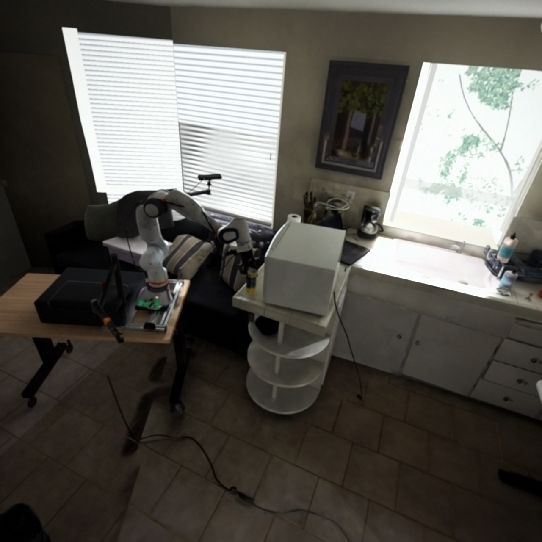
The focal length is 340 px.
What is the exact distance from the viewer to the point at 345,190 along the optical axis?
9.195ft

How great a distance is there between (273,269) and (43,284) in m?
1.649

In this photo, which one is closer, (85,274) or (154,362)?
(85,274)

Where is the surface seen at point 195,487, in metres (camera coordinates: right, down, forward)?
(-0.438, 1.252, 1.965)

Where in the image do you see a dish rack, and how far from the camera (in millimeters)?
[530, 273], 2364 millimeters

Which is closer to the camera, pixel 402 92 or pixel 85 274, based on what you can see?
pixel 85 274

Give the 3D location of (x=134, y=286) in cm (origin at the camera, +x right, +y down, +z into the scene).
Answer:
(-83.8, 9.5, 208.2)

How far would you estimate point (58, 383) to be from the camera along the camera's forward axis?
8.192ft

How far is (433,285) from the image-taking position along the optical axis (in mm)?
2227

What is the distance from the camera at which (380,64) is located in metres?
2.300

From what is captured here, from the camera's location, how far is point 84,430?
220.7 centimetres

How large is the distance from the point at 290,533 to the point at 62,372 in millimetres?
1957

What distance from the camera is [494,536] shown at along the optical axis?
6.105 ft

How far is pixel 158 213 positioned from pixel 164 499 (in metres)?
1.580

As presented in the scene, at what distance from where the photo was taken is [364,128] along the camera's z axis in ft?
8.294

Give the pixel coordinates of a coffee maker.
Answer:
(367,231)

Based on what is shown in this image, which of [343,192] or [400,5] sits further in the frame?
[343,192]

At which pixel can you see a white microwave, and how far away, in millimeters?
(313, 279), 1767 millimeters

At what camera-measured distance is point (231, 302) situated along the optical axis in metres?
2.747

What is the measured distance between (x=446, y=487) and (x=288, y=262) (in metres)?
1.701
